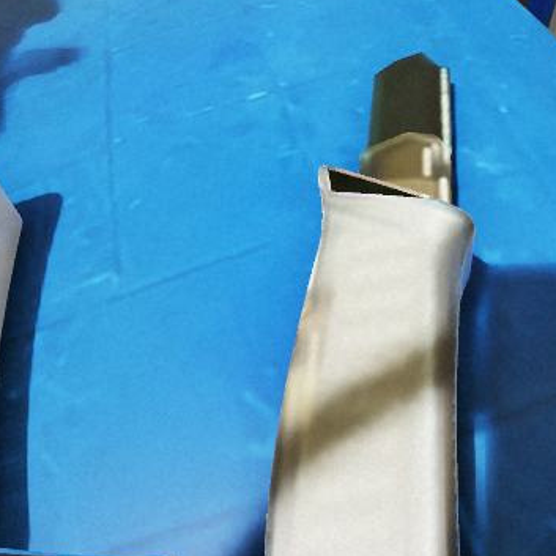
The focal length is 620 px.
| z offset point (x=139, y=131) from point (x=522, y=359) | 66 millimetres. |
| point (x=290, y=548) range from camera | 81 millimetres. |
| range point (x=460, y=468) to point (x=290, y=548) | 37 millimetres. |
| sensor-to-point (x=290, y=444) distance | 90 millimetres. |
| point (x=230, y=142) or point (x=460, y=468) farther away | Point (x=230, y=142). |
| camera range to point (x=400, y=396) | 91 millimetres. |
